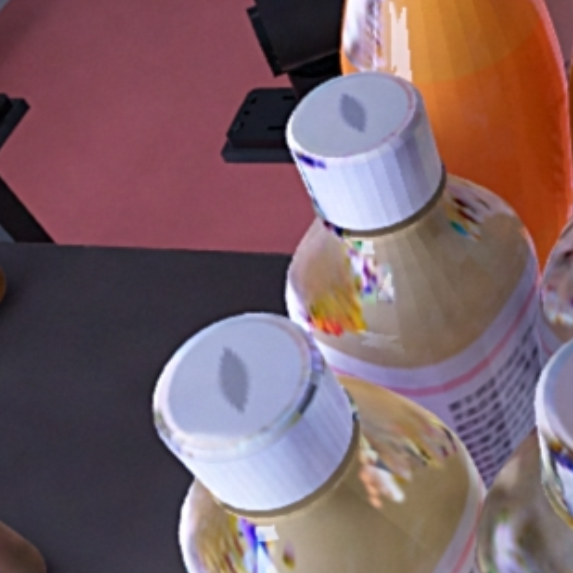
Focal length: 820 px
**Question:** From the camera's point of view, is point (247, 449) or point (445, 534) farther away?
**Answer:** Point (445, 534).

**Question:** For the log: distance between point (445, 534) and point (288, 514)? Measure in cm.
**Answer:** 3.6 cm.

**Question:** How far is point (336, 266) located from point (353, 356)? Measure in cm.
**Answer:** 2.2 cm.

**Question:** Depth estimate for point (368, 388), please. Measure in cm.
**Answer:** 17.9 cm.

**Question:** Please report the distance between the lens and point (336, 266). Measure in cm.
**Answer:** 19.4 cm.

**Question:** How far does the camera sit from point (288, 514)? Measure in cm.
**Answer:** 14.6 cm.

